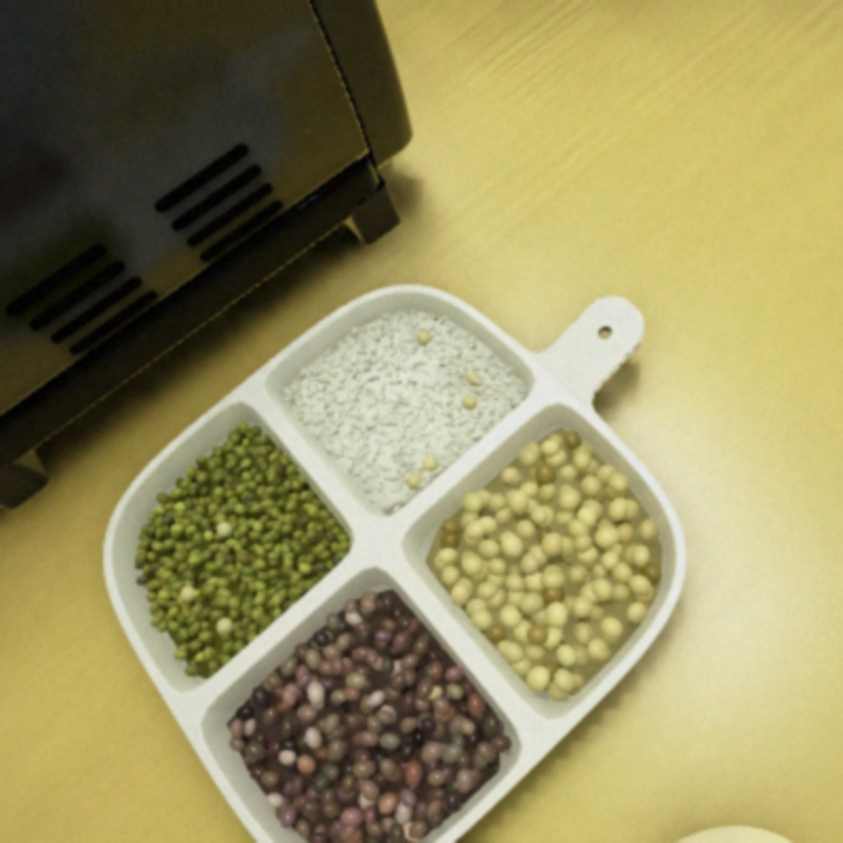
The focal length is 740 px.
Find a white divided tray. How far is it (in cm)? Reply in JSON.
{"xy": [540, 726], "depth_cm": 21.1}
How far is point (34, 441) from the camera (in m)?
0.269
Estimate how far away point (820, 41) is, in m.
0.315
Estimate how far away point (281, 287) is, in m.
0.307
